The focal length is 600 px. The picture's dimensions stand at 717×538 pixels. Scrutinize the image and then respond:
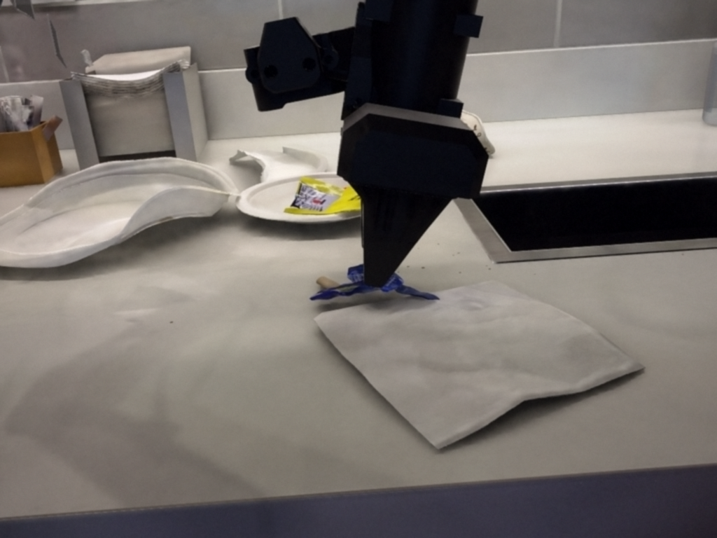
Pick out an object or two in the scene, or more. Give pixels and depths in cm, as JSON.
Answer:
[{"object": "blue candy wrapper", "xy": [358, 270], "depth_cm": 37.7}, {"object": "torn yellow wrapper", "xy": [329, 202], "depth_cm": 53.6}, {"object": "white napkin", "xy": [475, 355], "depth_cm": 29.5}]

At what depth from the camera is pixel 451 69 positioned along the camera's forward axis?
301mm

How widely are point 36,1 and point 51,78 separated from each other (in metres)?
0.10

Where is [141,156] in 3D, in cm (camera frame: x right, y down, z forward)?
(-28.8, -14.9, 79.9)

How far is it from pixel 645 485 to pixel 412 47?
215 millimetres

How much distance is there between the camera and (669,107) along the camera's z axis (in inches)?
35.92

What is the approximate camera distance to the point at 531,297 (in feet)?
1.16

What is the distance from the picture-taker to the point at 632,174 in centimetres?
59.9

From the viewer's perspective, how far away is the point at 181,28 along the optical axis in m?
0.85

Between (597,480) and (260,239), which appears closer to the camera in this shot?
(597,480)

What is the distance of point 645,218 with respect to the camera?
1.925ft

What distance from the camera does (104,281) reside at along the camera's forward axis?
422mm

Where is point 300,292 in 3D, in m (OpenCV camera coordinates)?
(-0.037, 0.015, 0.387)

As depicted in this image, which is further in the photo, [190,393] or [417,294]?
[417,294]

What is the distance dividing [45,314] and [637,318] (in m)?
0.35

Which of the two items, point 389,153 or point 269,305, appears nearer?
point 389,153

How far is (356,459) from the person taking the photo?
24.0 centimetres

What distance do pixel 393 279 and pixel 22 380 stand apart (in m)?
0.21
